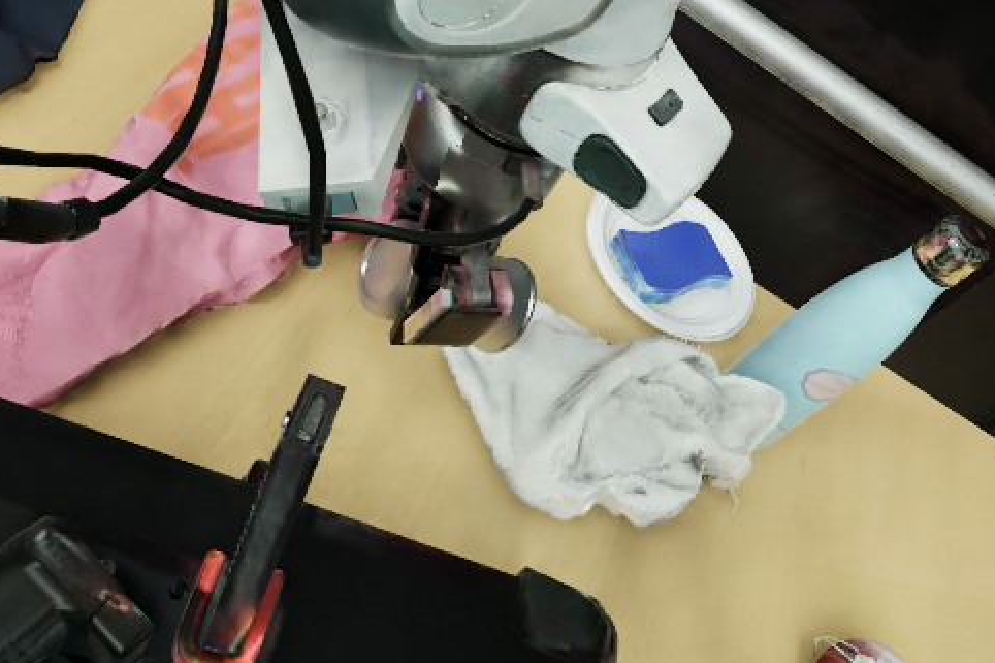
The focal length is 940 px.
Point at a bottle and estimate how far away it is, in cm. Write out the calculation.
Location: (797, 358)
Opposite edges: (804, 305), (859, 379)
Span in pixels = √((859 - 804)² + (379 - 305)²) = 92 px
Physical span ≈ 6.5 cm
Distance = focal length · physical span / span in pixels = 940 · 6.5 / 92 = 66.4 cm
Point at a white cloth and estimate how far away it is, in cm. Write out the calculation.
Location: (645, 420)
Opposite edges: (456, 384), (751, 464)
Span in pixels = √((751 - 456)² + (464 - 384)²) = 306 px
Physical span ≈ 21.7 cm
Distance = focal length · physical span / span in pixels = 940 · 21.7 / 306 = 66.7 cm
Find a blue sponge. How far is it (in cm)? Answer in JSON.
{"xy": [690, 250], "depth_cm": 83.0}
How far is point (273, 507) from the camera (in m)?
0.33
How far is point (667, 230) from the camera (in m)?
0.83
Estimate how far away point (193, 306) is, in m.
0.57
